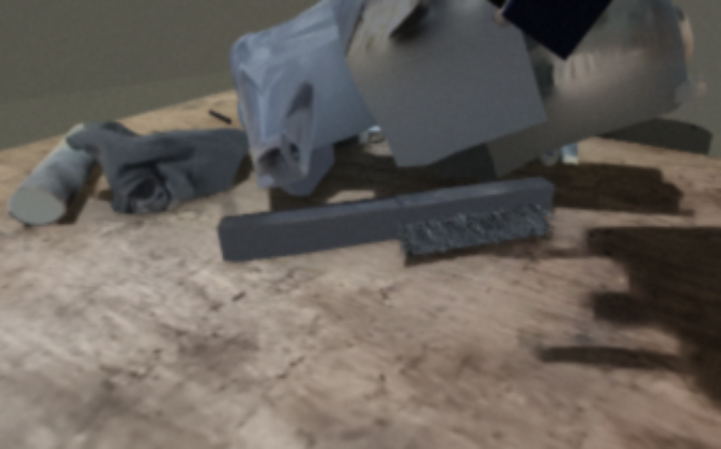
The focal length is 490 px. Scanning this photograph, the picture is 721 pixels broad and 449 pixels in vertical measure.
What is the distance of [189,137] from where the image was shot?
15.88 inches

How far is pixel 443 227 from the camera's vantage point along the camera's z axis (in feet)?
0.999

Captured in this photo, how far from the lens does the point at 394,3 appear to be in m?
0.310

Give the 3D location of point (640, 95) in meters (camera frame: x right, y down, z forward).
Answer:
(0.177, -0.083, 0.299)

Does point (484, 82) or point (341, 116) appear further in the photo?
point (341, 116)

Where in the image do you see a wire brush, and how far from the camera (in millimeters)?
(446, 217), 318 millimeters

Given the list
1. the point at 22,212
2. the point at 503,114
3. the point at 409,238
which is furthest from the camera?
the point at 22,212

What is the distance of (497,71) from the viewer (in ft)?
0.988

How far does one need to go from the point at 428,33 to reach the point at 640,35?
0.126m

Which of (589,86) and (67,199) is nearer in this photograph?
(589,86)

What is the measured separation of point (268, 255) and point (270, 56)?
5.77 inches

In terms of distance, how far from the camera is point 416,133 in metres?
0.334

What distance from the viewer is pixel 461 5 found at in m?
0.290

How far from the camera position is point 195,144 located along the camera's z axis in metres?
0.393

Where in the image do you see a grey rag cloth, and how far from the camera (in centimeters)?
(157, 182), 36.3 centimeters

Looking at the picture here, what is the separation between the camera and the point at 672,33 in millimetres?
281

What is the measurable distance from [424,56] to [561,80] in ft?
0.289

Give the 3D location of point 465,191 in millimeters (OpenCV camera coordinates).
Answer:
(72, -23, 325)

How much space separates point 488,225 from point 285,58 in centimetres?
18.2
